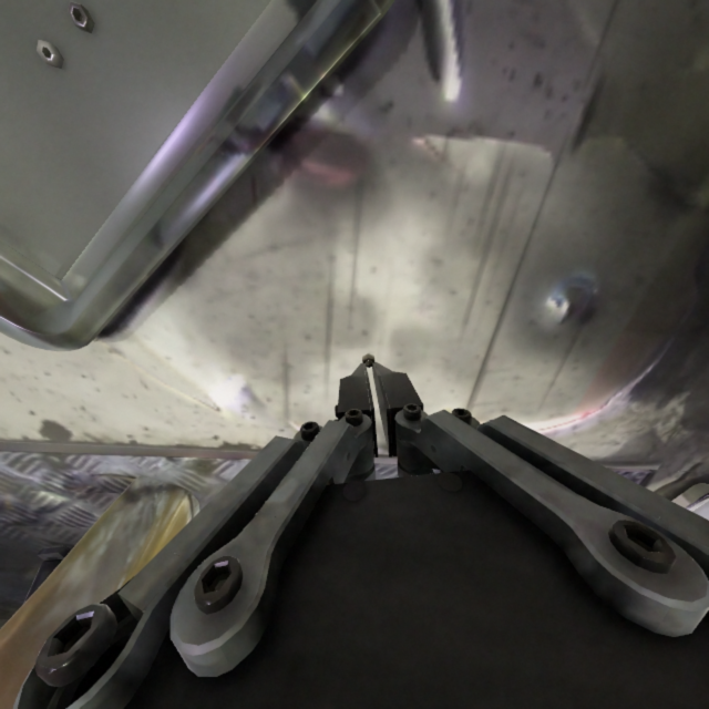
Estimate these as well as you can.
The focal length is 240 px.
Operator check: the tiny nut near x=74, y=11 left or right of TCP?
left
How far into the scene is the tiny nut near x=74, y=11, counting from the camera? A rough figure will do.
11 centimetres
